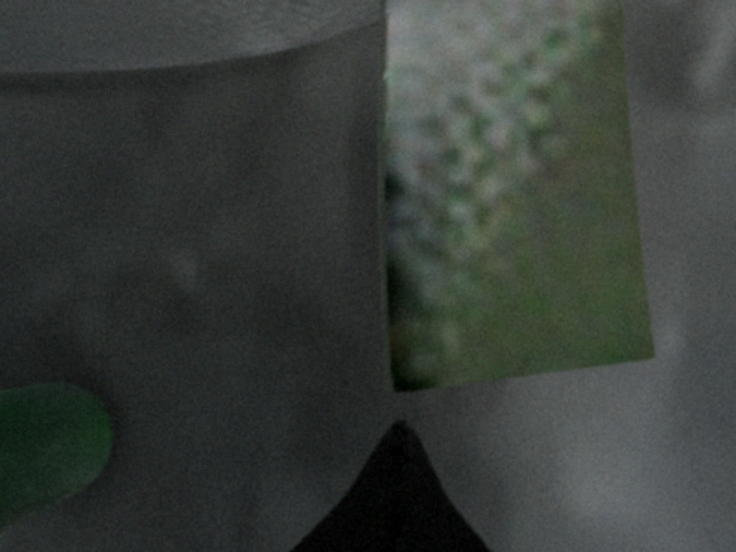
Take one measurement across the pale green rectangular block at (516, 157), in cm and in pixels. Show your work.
Actual size ≈ 6.1 cm
Endpoints: (377, 170), (632, 148)
Apparent size = sqrt((632 - 377)^2 + (170 - 148)^2) = 256 px
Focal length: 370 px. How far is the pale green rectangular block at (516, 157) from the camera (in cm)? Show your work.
Distance = focal length * actual size / apparent size = 370 * 6.1 / 256 = 8.8 cm
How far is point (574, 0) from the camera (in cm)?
9.1
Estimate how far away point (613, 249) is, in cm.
8.7
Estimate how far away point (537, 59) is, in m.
0.090
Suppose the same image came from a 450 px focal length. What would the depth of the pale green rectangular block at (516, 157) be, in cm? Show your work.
Distance = focal length * actual size / apparent size = 450 * 6.1 / 256 = 10.7 cm
